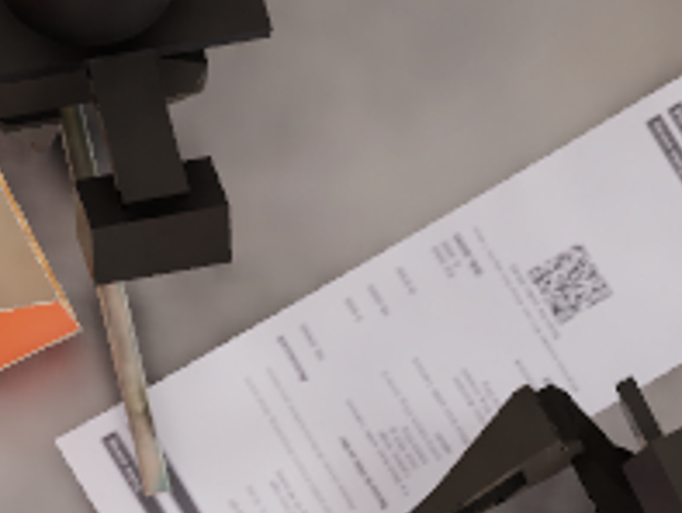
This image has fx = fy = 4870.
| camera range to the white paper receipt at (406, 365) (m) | 1.57 |
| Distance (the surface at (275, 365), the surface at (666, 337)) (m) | 0.13 |
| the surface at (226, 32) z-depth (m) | 1.48 |
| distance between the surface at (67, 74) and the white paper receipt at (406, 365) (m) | 0.16 |
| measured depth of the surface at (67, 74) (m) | 1.48 |
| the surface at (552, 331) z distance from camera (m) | 1.58 |
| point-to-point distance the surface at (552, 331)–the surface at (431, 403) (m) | 0.05 |
